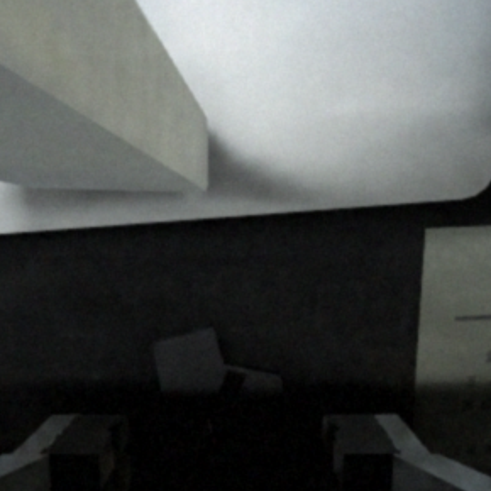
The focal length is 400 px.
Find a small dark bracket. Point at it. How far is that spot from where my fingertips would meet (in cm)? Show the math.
Where the fingertips would meet: pixel (226, 444), depth ≈ 8.6 cm
Small dark bracket: pixel (188, 373), depth ≈ 9.1 cm
Ahead = object depth - fingertip depth = 9.1 - 8.6 = 0.5 cm
Right of the fingertips ≈ -0.9 cm
Down from the fingertips ≈ -1.4 cm
Total distance = √(ahead² + right² + down²) = √(0.5² + (-0.9)² + (-1.4)²) = 1.7 cm
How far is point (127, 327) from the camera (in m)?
0.091
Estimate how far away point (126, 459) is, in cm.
8.4
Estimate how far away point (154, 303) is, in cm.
9.0
